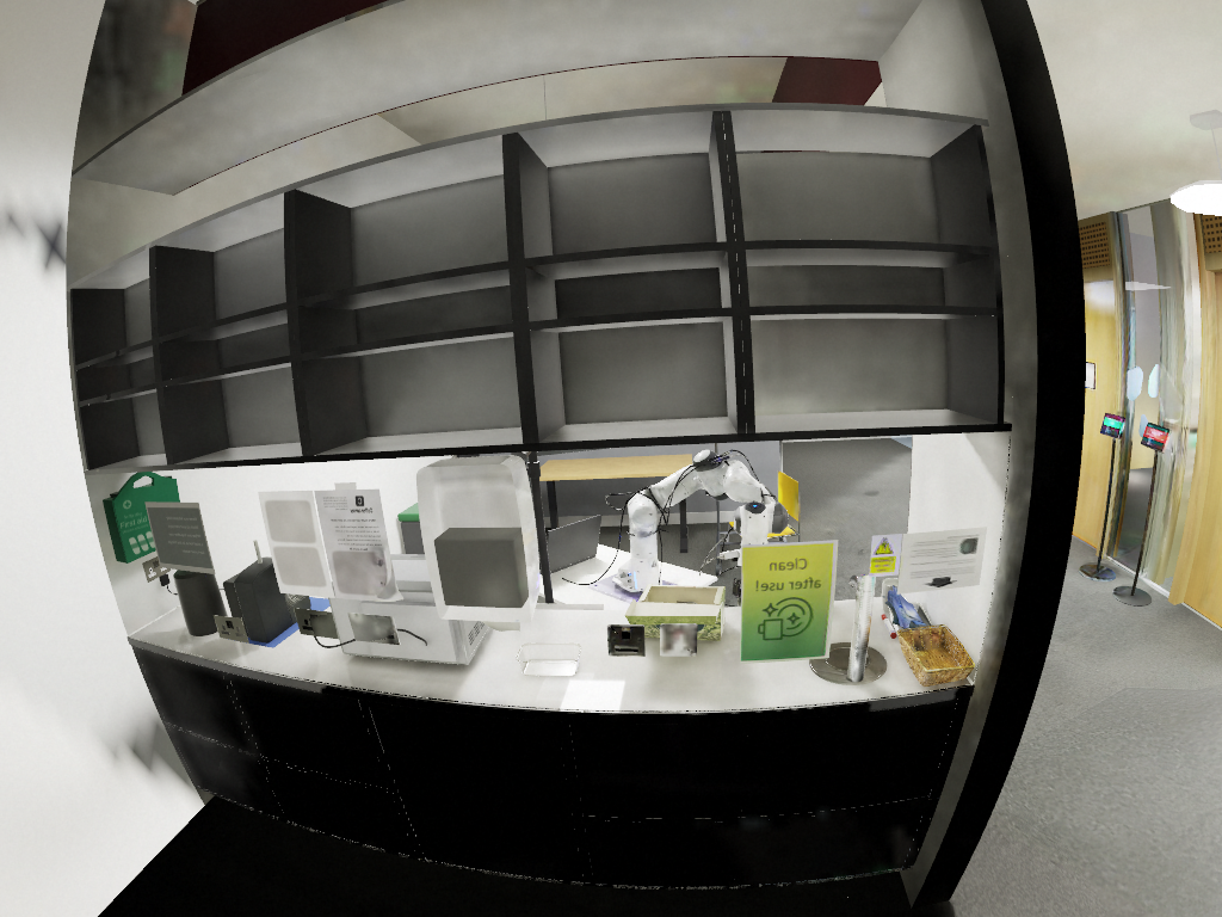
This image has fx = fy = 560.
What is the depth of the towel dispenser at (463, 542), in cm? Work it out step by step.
True size: about 27.7 cm
Edges: (423, 547), (536, 535)
Size in pixels = sqrt((536 - 423)^2 + (547 - 535)^2) = 114 px
Depth = focal length * true size / size in pixels = 560 * 27.7 / 114 = 136.1 cm
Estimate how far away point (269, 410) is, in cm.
155.9
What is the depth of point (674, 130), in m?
1.10
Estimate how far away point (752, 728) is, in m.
1.25
